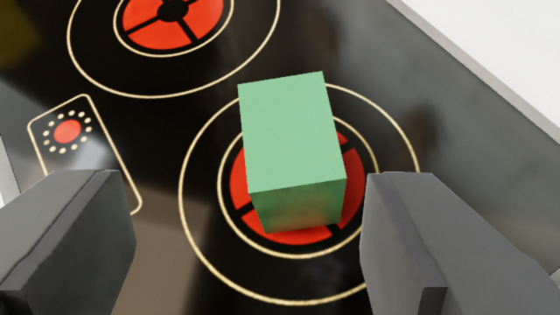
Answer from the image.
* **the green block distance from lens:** 105 mm
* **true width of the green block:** 27 mm
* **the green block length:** 51 mm
